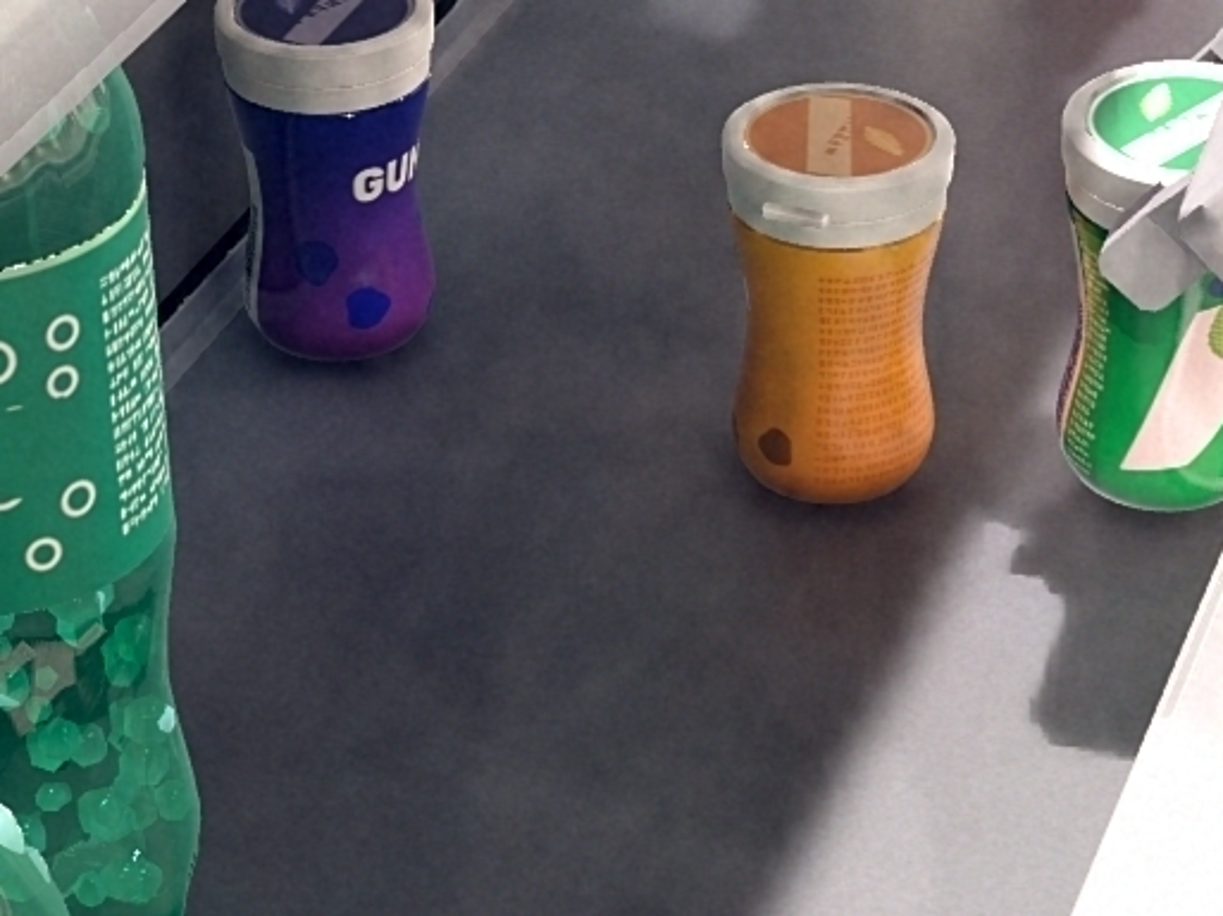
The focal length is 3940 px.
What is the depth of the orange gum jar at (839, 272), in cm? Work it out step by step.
True span ≈ 9.3 cm
Opposite edges: (839, 84), (839, 503)
Apparent span = 503 − 84 = 419 px
Depth = focal length × true span / apparent span = 3940 × 9.3 / 419 = 87.5 cm
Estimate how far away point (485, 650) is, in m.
0.844
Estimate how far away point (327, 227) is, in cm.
92.2
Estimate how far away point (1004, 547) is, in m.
0.879
